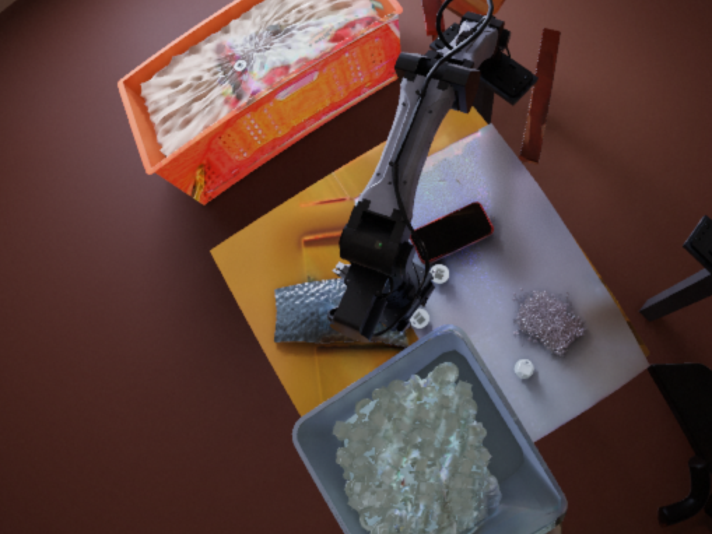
- point-to-point distance the black red rounded slab at (446, 236)–the tub at (385, 438): 35.2 centimeters.
- estimated depth of the tub at (385, 438): 78.9 centimeters.
- the black red rounded slab at (446, 236) depth value: 92.7 centimeters.
